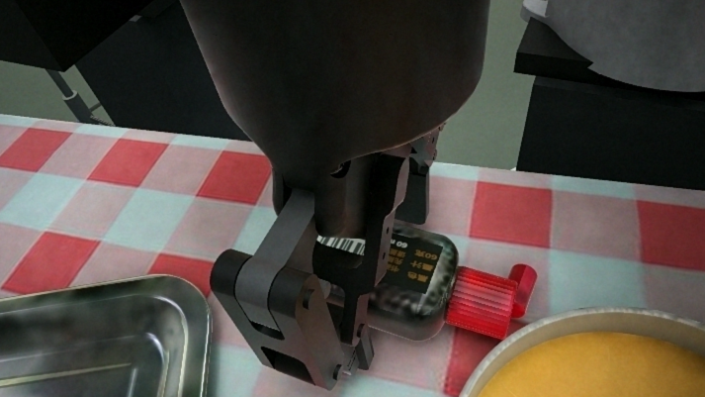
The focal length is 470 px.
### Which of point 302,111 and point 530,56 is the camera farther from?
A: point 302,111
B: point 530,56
B

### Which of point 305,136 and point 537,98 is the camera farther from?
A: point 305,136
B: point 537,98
B

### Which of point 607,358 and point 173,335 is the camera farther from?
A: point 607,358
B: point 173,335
B

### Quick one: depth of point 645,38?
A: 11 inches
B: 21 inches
A

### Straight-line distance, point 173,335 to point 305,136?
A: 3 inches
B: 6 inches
B

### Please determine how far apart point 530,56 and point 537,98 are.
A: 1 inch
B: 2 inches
A

